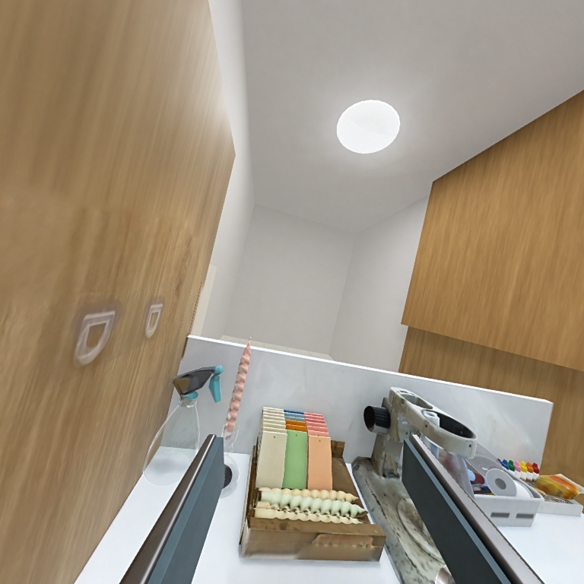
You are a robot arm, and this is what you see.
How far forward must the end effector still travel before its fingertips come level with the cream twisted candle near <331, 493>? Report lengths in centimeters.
25.1 centimeters
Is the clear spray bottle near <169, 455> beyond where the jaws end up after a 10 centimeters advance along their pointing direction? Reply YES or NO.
YES
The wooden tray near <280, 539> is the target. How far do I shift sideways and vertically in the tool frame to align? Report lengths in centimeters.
Left: 2.6 centimeters / down: 31.3 centimeters
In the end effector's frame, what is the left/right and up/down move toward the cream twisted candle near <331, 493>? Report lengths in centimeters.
Right: 6.5 centimeters / down: 32.2 centimeters
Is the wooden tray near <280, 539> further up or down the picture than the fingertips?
Down
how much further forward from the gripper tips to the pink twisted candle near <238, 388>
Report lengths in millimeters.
300 millimeters
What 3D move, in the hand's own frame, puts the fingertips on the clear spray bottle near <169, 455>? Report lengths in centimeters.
Left: 23.0 centimeters / down: 24.4 centimeters / forward: 25.0 centimeters
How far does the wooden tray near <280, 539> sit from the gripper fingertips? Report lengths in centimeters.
36.2 centimeters
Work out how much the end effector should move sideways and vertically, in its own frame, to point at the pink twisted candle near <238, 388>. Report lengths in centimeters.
Left: 11.7 centimeters / down: 14.8 centimeters
